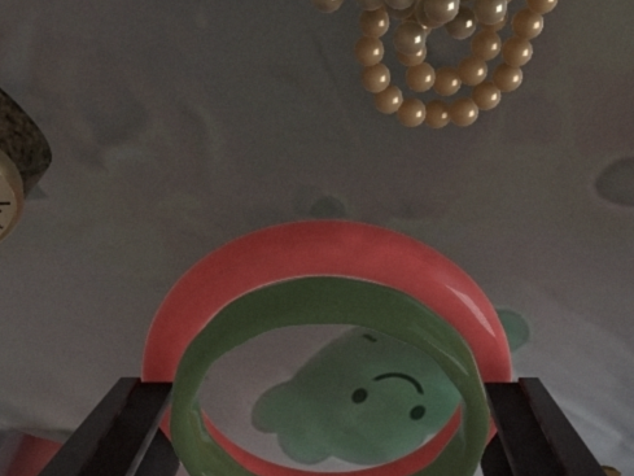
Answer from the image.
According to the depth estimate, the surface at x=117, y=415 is 0.15 m from the camera.
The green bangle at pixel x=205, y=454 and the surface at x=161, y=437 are 0.01 m apart.
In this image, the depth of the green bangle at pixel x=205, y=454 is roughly 0.17 m.
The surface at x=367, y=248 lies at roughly 0.15 m from the camera.
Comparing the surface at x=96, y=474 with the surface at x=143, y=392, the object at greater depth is the surface at x=143, y=392.
